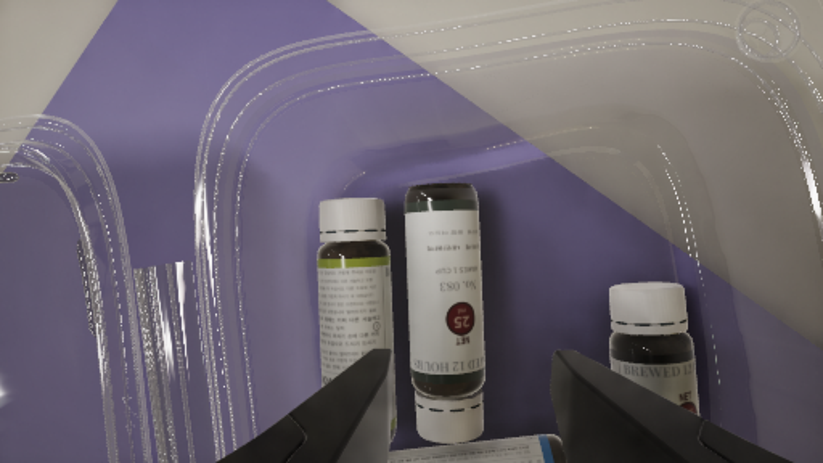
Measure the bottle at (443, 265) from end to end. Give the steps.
True span ~ 6.5 cm
Edges: (440, 183), (449, 398)
Span in pixels = sqrt((449 - 440)**2 + (398 - 183)**2) = 215 px
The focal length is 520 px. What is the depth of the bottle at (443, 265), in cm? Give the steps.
Distance = focal length * true span / span in pixels = 520 * 6.5 / 215 = 15.7 cm
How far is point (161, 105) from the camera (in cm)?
19.6
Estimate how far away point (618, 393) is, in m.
0.082
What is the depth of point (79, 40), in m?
0.202
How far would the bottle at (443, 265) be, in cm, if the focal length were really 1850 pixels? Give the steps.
Distance = focal length * true span / span in pixels = 1850 * 6.5 / 215 = 55.9 cm
